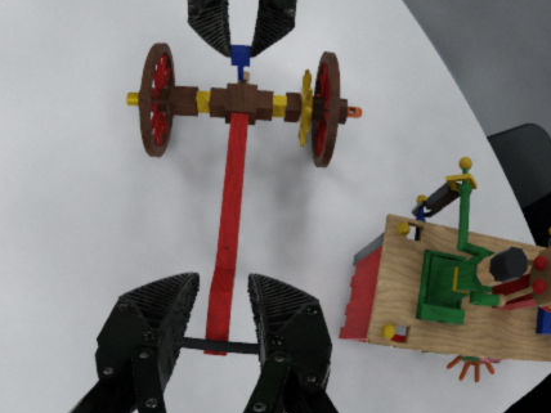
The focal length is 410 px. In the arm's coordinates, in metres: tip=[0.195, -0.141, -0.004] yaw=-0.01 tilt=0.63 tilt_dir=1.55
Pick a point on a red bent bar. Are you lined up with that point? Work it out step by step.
Red bent bar: pixel (229, 212)
Spot straight below the gripper: (226, 288)
Gap right in the image ≈ 0.000 m
Gap up in the image ≈ 0.058 m
Image right, in the arm's axes = (cos(yaw), sin(yaw)) = (cos(-0.01), sin(-0.01)) = (1.000, -0.010)
Image up, in the arm's axes = (-sin(yaw), cos(yaw)) = (0.010, 1.000)
Move = gap right · image right + gap up · image up = 0.000 · (1.000, -0.010) + 0.058 · (0.010, 1.000) = (0.001, 0.058) m
New position = tip + move = (0.195, -0.141) + (0.001, 0.058) = (0.196, -0.083) m
Length of the move = √(0.001² + 0.058²) = 0.058 m
Lined up (within 0.02 m)? 0.058 ≥ 0.02, so no
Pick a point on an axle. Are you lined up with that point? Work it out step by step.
Axle: pixel (233, 102)
Spot straight below the gripper: (226, 288)
Gap right in the image ≈ 0.001 m
Gap up in the image ≈ 0.152 m
Image right, in the arm's axes = (cos(yaw), sin(yaw)) = (cos(-0.01), sin(-0.01)) = (1.000, -0.010)
Image up, in the arm's axes = (-sin(yaw), cos(yaw)) = (0.010, 1.000)
Move = gap right · image right + gap up · image up = 0.001 · (1.000, -0.010) + 0.152 · (0.010, 1.000) = (0.003, 0.152) m
New position = tip + move = (0.195, -0.141) + (0.003, 0.152) = (0.198, 0.011) m
Length of the move = √(0.003² + 0.152²) = 0.152 m
Lined up (within 0.02 m)? 0.152 ≥ 0.02, so no
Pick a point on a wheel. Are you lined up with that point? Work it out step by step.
Wheel: pixel (323, 126)
Spot straight below the gripper: (226, 288)
Gap right in the image ≈ 0.077 m
Gap up in the image ≈ 0.134 m
Image right, in the arm's axes = (cos(yaw), sin(yaw)) = (cos(-0.01), sin(-0.01)) = (1.000, -0.010)
Image up, in the arm's axes = (-sin(yaw), cos(yaw)) = (0.010, 1.000)
Move = gap right · image right + gap up · image up = 0.077 · (1.000, -0.010) + 0.134 · (0.010, 1.000) = (0.078, 0.133) m
New position = tip + move = (0.195, -0.141) + (0.078, 0.133) = (0.273, -0.008) m
Length of the move = √(0.078² + 0.133²) = 0.154 m
Lined up (within 0.02 m)? 0.154 ≥ 0.02, so no
